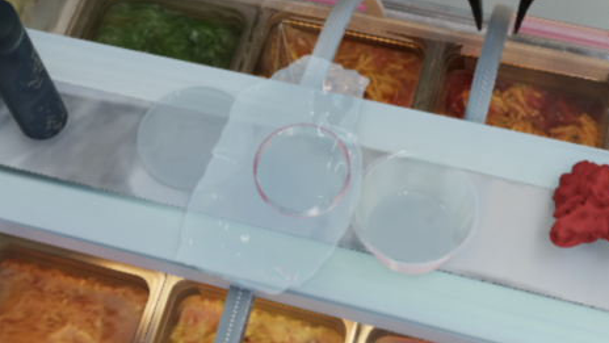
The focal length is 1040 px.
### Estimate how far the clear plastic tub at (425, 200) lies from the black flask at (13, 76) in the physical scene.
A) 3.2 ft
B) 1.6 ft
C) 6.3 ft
B) 1.6 ft

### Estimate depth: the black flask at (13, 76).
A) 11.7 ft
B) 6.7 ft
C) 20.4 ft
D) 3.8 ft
D) 3.8 ft

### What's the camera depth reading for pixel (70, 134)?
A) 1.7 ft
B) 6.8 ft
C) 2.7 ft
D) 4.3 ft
D) 4.3 ft

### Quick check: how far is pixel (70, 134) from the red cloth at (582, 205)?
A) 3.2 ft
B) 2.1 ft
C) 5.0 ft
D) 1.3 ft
B) 2.1 ft

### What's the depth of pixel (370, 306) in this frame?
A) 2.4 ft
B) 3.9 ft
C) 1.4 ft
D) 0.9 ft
B) 3.9 ft

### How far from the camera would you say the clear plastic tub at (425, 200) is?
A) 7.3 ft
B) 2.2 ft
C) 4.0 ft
C) 4.0 ft

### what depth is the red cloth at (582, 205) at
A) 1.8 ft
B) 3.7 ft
B) 3.7 ft

